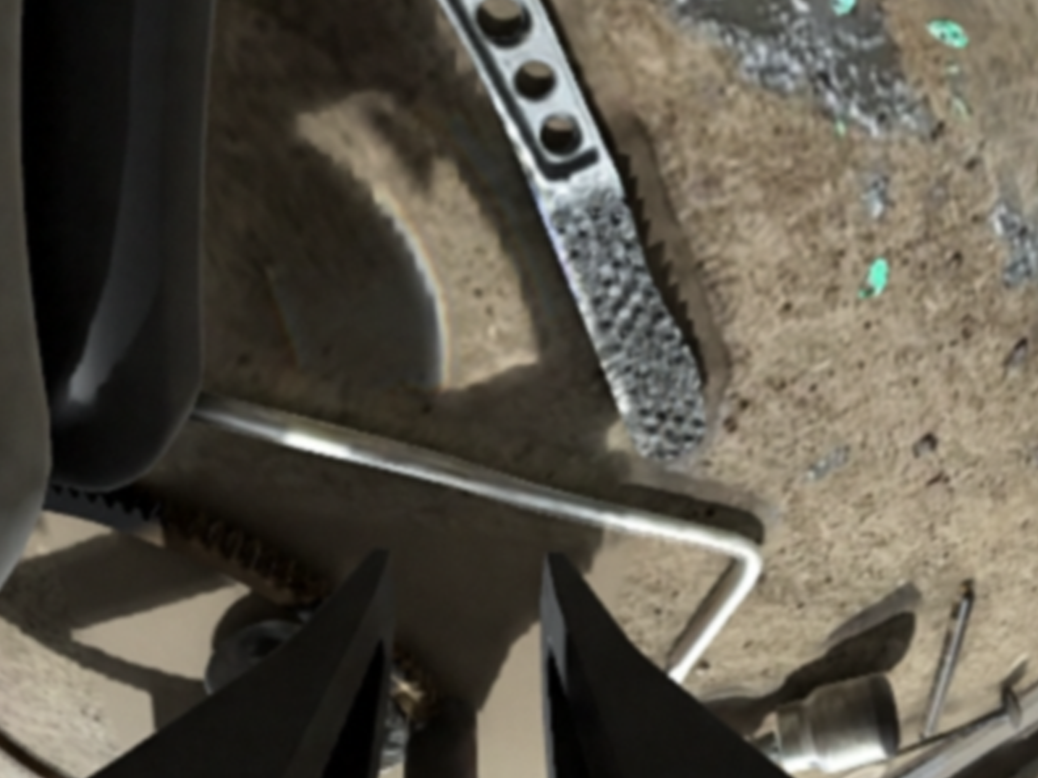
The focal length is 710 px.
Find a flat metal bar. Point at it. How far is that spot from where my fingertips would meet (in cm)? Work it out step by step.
Where the fingertips would meet: pixel (468, 577), depth: about 11.5 cm
Flat metal bar: pixel (601, 237), depth: about 24.2 cm
Forward = object depth - fingertip depth = 24.2 - 11.5 = 12.7 cm
Right of the fingertips: about 4.3 cm
Down from the fingertips: about -7.9 cm
Total distance = sqrt(forward^2 + right^2 + down^2) = sqrt(12.7^2 + 4.3^2 + (-7.9)^2) = 15.6 cm
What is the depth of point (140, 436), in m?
0.163
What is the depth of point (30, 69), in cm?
11.1
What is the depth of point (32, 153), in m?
0.119
